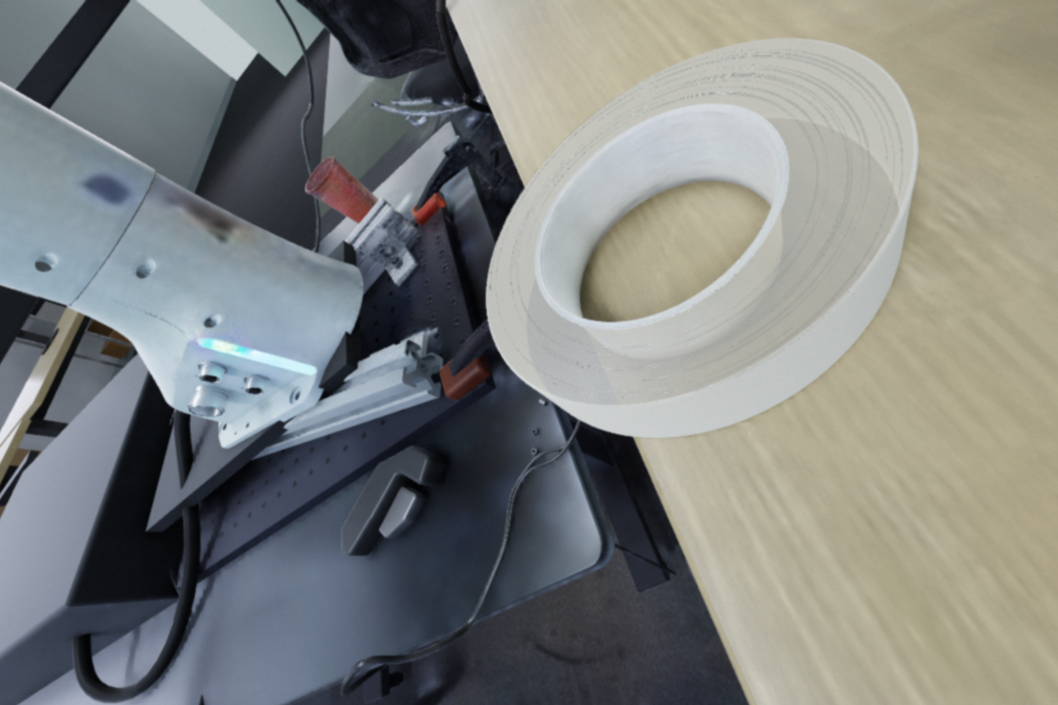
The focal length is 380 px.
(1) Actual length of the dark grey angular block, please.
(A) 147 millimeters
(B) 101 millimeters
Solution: B
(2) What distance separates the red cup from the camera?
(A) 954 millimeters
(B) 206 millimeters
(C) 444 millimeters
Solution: C
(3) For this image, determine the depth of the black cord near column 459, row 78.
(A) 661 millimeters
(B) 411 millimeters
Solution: B
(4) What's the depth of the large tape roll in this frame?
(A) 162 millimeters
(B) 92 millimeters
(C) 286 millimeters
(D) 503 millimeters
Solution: B
